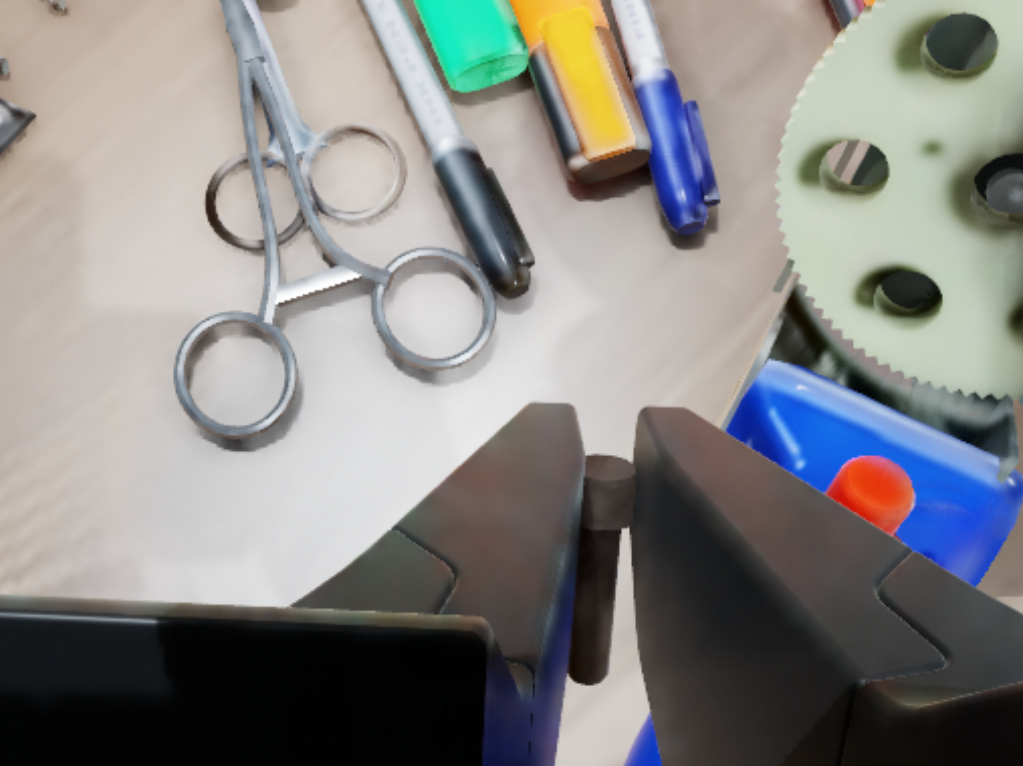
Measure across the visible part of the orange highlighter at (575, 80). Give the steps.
Real span ≈ 2.3 cm
Opposite edges: (539, 93), (623, 63)
Apparent span = sqrt((623 - 539)^2 + (93 - 63)^2) = 89 px
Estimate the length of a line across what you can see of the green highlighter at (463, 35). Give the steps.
Real span ≈ 2.3 cm
Opposite edges: (433, 48), (514, 14)
Apparent span = sqrt((514 - 433)^2 + (48 - 14)^2) = 88 px
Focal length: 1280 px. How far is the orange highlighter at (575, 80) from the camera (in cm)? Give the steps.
Distance from the camera = focal length * real span / apparent span = 1280 * 2.3 / 89 = 33.1 cm
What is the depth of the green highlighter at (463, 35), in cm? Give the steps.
Distance from the camera = focal length * real span / apparent span = 1280 * 2.3 / 88 = 33.5 cm
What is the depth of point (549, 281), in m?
0.336
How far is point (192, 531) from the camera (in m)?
0.322
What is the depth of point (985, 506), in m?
0.230
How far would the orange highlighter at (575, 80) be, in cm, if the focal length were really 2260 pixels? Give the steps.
Distance from the camera = focal length * real span / apparent span = 2260 * 2.3 / 89 = 58.4 cm
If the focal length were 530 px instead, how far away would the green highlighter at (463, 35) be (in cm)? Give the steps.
Distance from the camera = focal length * real span / apparent span = 530 * 2.3 / 88 = 13.9 cm
